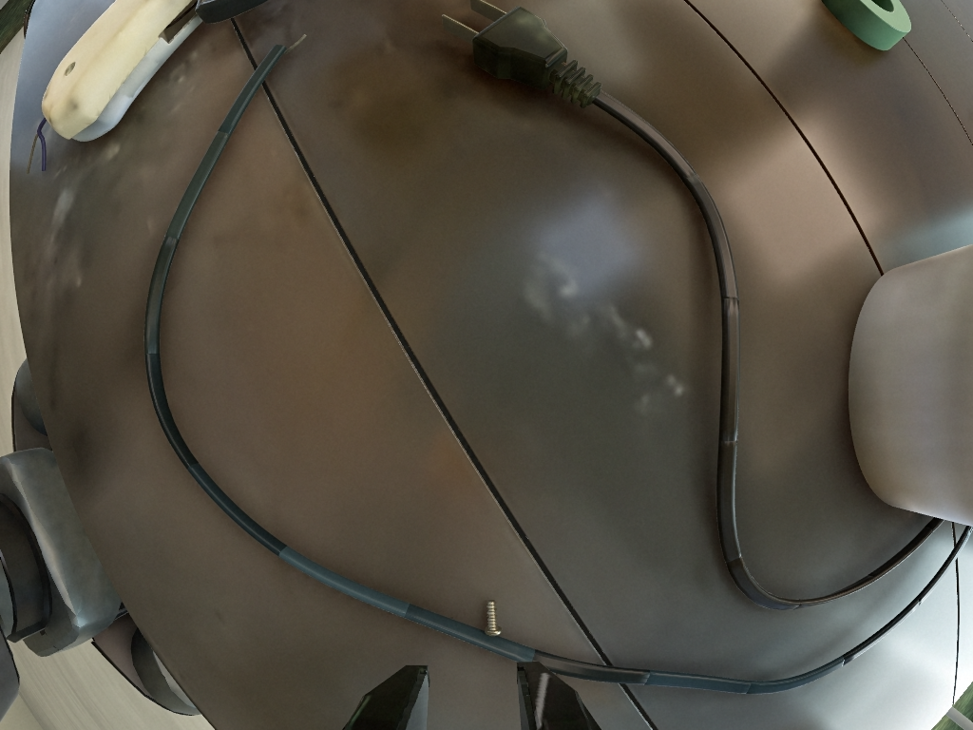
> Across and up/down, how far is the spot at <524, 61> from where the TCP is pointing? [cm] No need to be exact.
Right 1 cm and up 14 cm.
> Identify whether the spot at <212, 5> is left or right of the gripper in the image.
Left.
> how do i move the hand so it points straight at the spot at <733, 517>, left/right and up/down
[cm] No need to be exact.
Right 7 cm and up 2 cm.
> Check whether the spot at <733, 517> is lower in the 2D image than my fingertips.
No.
